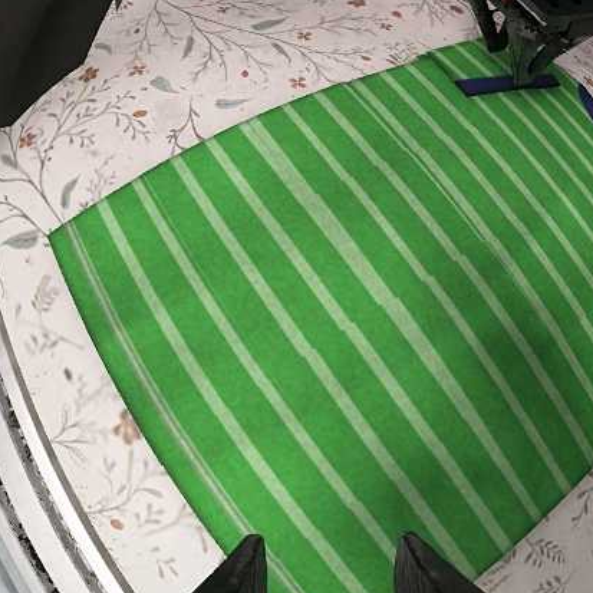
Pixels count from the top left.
> how far forward along the gripper's axis is pixel x=59, y=565 relative to the finger tips
Reply in plain English.
Pixel x=59, y=565: 6.9 cm.
> I want to know the distance between the gripper fingertips and pixel x=503, y=98. Reply in plain English.
I estimate 34.2 cm.
> How far does the TCP still need to travel forward to reach the level of pixel x=247, y=132? Reply in plain English.
Roughly 21.5 cm ahead of the tips.
> Relative to my gripper, is pixel x=247, y=132 on the left or the right? Reply in plain English.
Easy: left.
